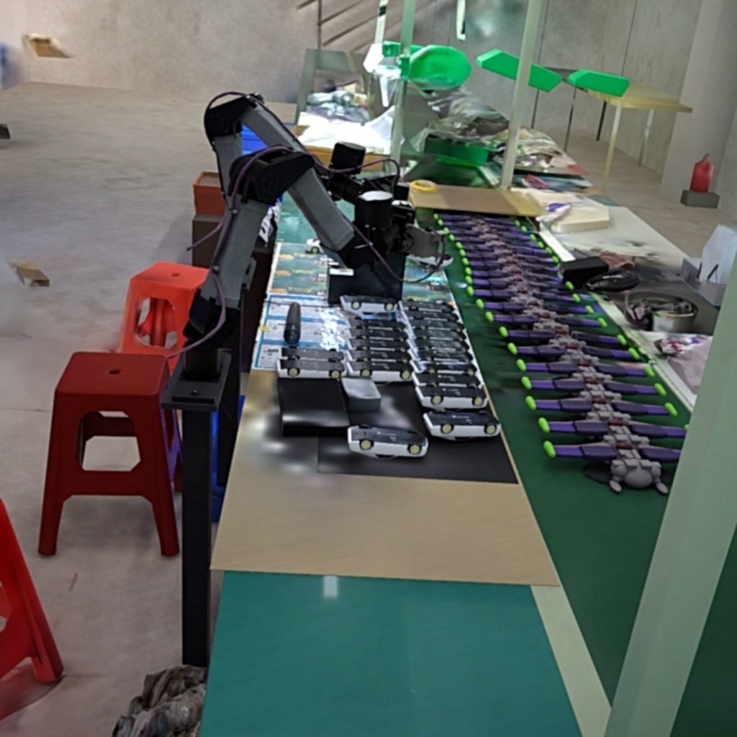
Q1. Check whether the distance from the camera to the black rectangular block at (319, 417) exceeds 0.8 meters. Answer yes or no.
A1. Yes.

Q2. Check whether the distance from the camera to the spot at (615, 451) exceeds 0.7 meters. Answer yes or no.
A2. Yes.

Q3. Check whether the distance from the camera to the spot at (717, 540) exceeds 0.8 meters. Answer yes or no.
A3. No.

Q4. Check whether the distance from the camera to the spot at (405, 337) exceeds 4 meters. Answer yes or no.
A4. No.

